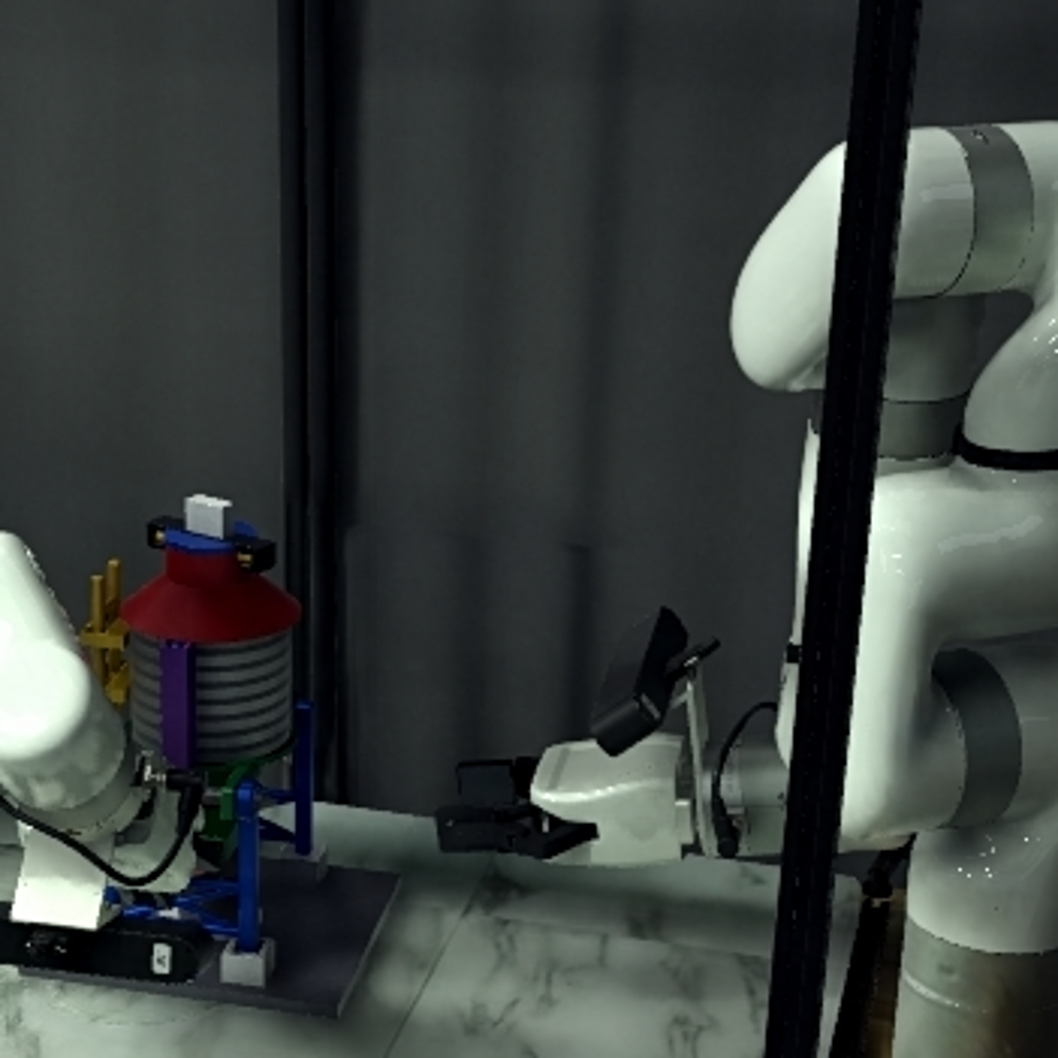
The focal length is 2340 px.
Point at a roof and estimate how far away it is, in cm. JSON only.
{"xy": [182, 607], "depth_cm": 157.5}
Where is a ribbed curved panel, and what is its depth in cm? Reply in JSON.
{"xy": [227, 724], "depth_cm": 158.9}
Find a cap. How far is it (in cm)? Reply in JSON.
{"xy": [206, 532], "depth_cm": 159.0}
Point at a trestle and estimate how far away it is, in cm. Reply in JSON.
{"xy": [248, 932], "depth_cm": 160.1}
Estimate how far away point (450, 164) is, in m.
1.848
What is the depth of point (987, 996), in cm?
132.5
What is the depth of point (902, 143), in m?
0.857
